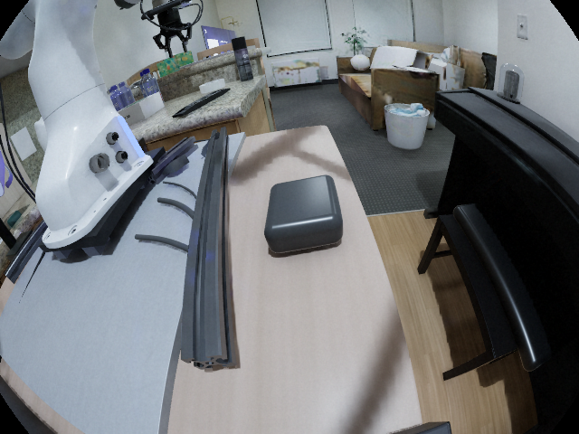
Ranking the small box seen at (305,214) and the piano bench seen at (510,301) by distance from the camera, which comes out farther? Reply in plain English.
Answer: Between the small box seen at (305,214) and the piano bench seen at (510,301), the object deeper in the scene is the piano bench.
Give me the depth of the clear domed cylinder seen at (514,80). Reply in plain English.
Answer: Seen from the camera, the clear domed cylinder seen at (514,80) lies at a depth of 51.5 cm.
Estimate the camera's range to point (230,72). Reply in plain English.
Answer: Point (230,72) has a depth from the camera of 80.7 cm.
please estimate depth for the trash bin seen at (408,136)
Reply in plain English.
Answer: Measured from the camera, the trash bin seen at (408,136) is 175.1 cm away.
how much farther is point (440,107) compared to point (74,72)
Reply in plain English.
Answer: Seen from the camera, point (440,107) lies further off than point (74,72) by about 61.9 cm.
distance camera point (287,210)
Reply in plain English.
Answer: In this image, the depth of point (287,210) is roughly 18.2 cm.
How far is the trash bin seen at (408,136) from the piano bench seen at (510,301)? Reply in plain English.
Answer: Measured point to point, the trash bin seen at (408,136) and the piano bench seen at (510,301) are 166.3 cm apart.
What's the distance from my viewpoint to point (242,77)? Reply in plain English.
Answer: From where the picture was taken, point (242,77) is about 73.9 cm away.
